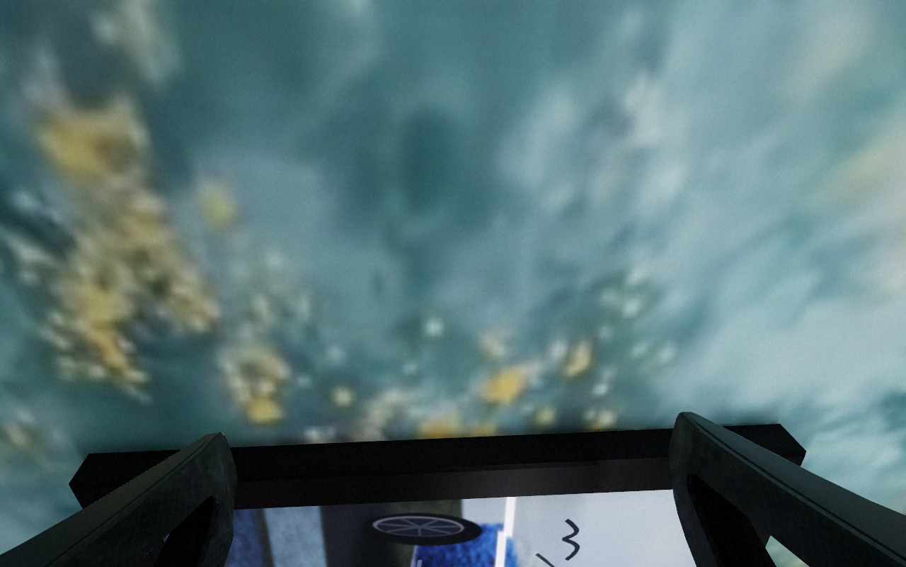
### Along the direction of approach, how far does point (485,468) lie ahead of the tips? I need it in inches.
~1.0 inches

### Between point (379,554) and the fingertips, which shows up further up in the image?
The fingertips

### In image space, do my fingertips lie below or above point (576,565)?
Above

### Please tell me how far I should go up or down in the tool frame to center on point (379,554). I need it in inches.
Down: 3.4 inches

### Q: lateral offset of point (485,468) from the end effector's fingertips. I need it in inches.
Right: 0.4 inches

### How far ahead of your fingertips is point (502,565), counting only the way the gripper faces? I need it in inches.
~1.3 inches

